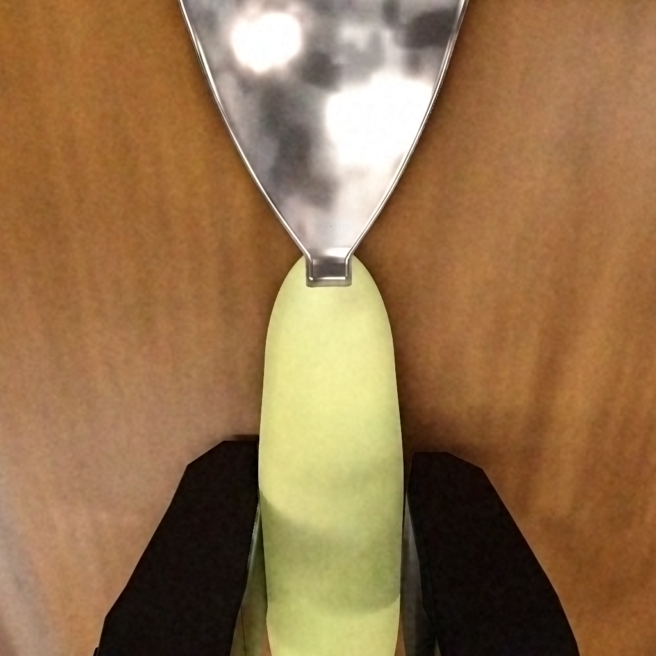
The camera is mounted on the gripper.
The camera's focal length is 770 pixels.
<question>How far away does the point at (287, 155) sit from the point where this was shot?</question>
<answer>92 mm.</answer>
<question>How far does the camera sit from the point at (266, 24)?</question>
<answer>86 mm.</answer>
<question>Camera distance of the point at (350, 109)?</question>
<answer>91 mm.</answer>
<question>Which one's further back, the point at (232, 543) or the point at (202, 32)?</question>
<answer>The point at (232, 543).</answer>
<question>what depth is the point at (503, 505) at</question>
<answer>110 mm.</answer>
<question>If you stretched a string from the point at (264, 190) straight to the point at (350, 109), how long would it be?</question>
<answer>14 mm.</answer>
